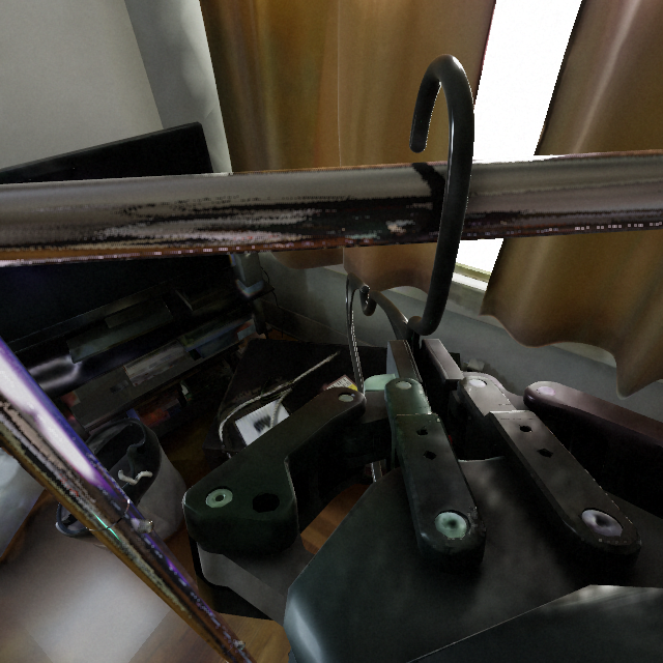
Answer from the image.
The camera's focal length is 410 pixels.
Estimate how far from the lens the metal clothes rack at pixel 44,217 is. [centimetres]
11.1 cm.
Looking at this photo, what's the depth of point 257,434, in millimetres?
1442 mm.
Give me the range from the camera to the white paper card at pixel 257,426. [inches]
57.7 in.
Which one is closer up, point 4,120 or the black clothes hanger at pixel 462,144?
The black clothes hanger at pixel 462,144.
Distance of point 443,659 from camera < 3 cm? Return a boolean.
False
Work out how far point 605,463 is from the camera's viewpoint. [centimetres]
10.8 cm.
